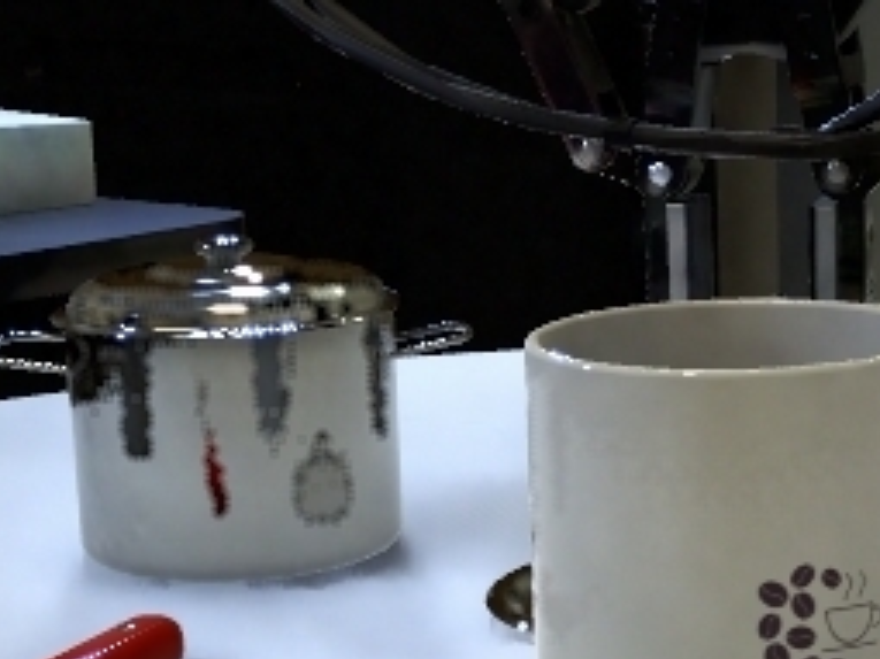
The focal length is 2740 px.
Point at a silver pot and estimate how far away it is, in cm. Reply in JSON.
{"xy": [226, 433], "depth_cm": 71.8}
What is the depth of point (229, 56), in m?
2.022
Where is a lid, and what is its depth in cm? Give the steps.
Pixel: (153, 308)
Edge pixels: (82, 286), (383, 286)
Size in the image = 383 − 82 = 301 px
True size ≈ 8.1 cm
Depth = focal length × true size ÷ size in the image = 2740 × 8.1 ÷ 301 = 73.7 cm
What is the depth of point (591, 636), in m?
0.511
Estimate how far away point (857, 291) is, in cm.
68.9
